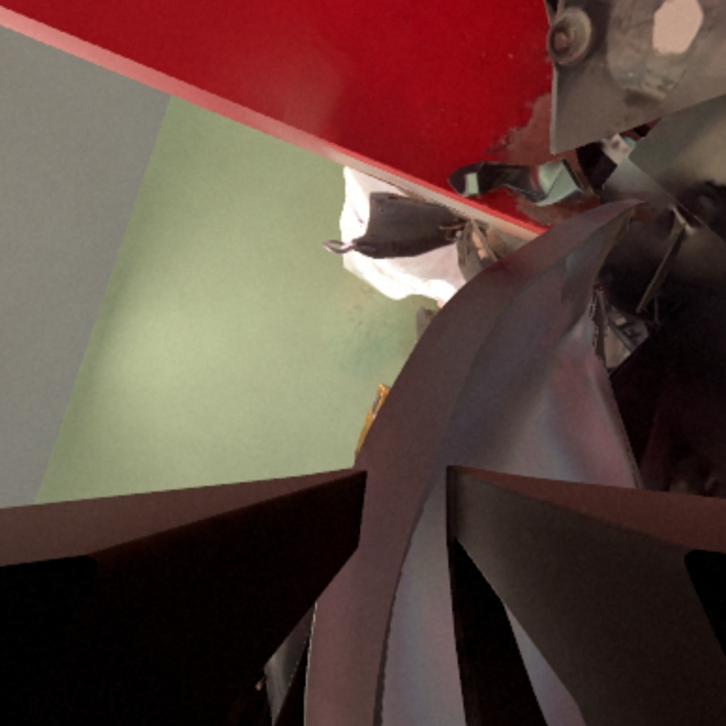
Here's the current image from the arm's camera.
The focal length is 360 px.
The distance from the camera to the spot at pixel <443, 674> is 95 millimetres.
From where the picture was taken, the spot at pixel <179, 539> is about 19 millimetres away.
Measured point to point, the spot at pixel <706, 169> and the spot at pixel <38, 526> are 531 millimetres apart.
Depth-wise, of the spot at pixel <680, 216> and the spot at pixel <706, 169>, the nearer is the spot at pixel <706, 169>.
